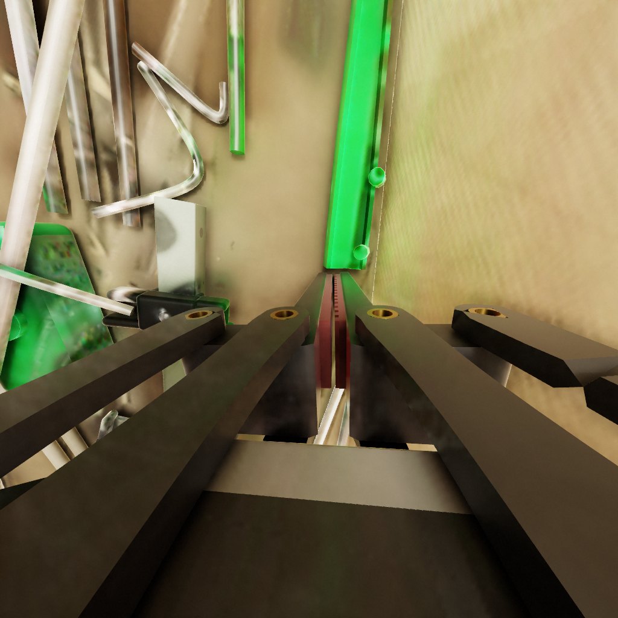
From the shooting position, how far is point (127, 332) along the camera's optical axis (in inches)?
4.78

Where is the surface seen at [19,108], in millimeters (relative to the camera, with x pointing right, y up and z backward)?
(-114, 79, -87)

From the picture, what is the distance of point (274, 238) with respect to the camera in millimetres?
115

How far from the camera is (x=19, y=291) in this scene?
0.08m

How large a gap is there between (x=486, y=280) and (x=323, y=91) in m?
0.10

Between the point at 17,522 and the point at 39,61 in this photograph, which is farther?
the point at 39,61

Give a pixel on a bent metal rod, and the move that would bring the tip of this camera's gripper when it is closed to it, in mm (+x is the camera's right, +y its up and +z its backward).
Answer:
(188,137), offset (-64, 64, 30)

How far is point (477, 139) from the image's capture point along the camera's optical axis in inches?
2.48

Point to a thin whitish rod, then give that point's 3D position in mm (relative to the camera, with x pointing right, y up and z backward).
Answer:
[57, 67], at (-73, 71, -65)

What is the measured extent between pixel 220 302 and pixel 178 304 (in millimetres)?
17

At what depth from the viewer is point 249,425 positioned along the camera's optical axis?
0.169 feet

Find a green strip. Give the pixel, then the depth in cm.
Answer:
(343, 200), 10.6 cm

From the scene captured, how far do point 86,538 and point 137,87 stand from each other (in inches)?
5.51

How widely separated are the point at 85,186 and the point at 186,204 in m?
0.04

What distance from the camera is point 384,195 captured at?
11.7 centimetres

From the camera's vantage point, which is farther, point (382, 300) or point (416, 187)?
point (382, 300)

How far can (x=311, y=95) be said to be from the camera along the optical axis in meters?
0.10

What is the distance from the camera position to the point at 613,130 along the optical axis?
38 millimetres

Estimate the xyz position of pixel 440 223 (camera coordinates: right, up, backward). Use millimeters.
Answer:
(46, 30, -77)

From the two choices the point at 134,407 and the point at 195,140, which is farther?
the point at 134,407
